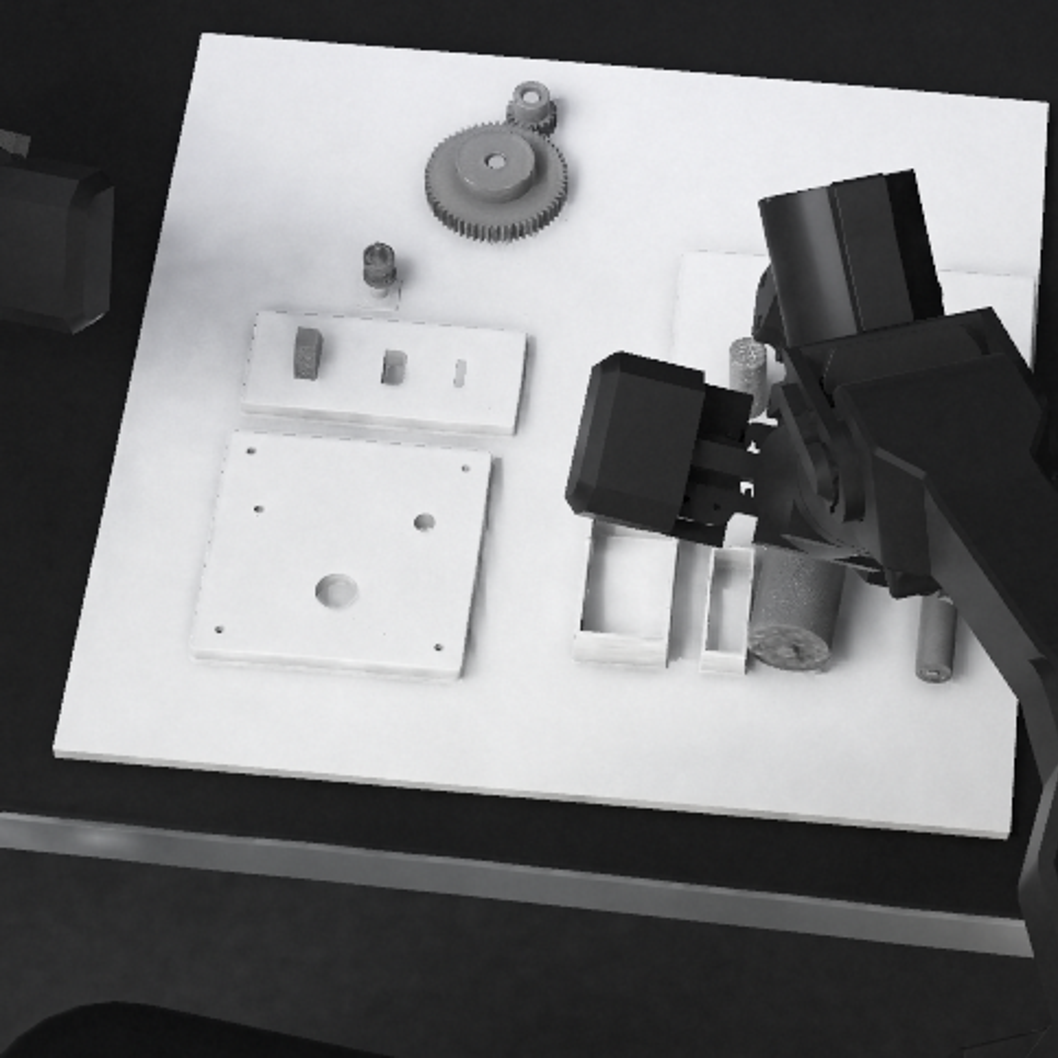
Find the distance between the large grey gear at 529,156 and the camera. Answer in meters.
~1.89 meters
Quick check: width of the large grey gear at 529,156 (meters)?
~0.06 meters
